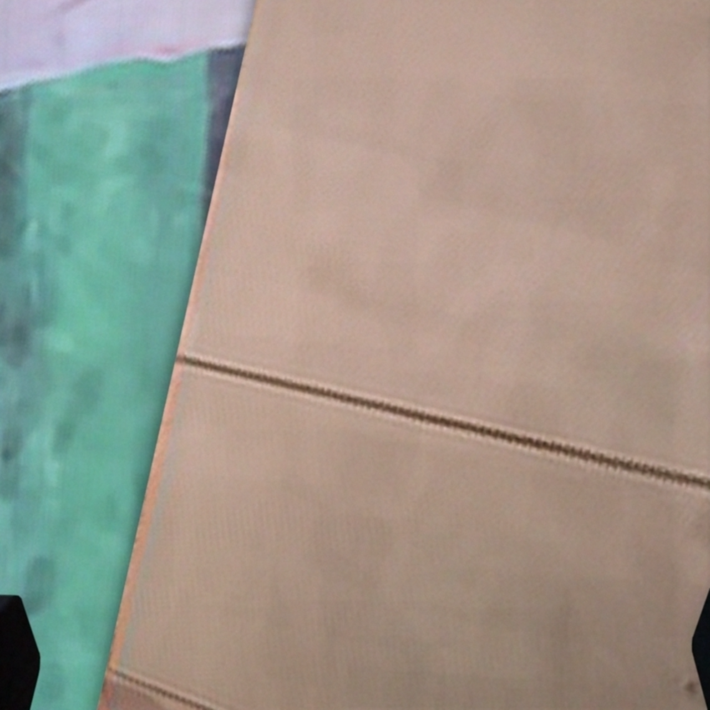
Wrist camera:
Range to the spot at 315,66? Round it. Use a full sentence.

In this image, the depth of the spot at 315,66 is roughly 19 centimeters.

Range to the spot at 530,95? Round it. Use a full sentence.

In this image, the depth of the spot at 530,95 is roughly 18 centimeters.

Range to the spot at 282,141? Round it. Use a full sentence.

In this image, the depth of the spot at 282,141 is roughly 20 centimeters.

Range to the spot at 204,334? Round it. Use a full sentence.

In this image, the depth of the spot at 204,334 is roughly 20 centimeters.

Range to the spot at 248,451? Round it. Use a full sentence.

In this image, the depth of the spot at 248,451 is roughly 20 centimeters.

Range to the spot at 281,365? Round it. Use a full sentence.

In this image, the depth of the spot at 281,365 is roughly 19 centimeters.

